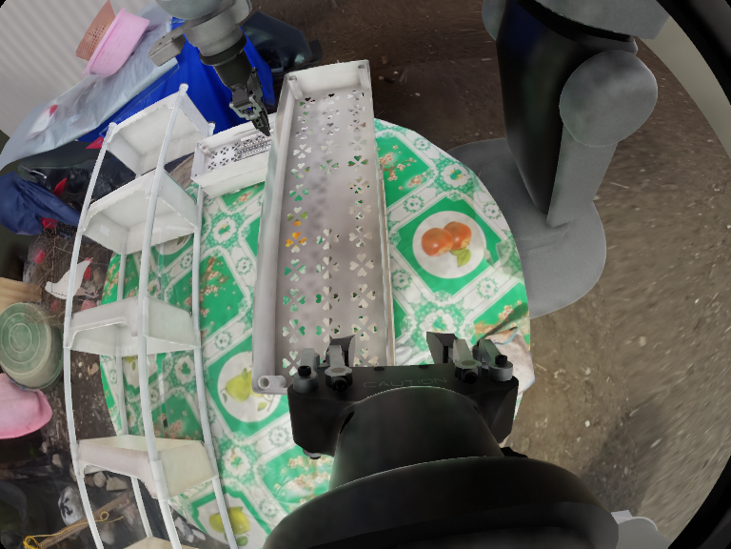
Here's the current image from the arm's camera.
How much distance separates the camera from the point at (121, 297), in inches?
20.3 in
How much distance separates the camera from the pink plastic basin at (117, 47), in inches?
23.0 in
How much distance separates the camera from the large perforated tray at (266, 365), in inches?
9.0 in
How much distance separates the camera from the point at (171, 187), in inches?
18.0 in
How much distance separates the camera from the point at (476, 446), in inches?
2.2 in
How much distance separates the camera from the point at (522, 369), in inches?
15.5 in
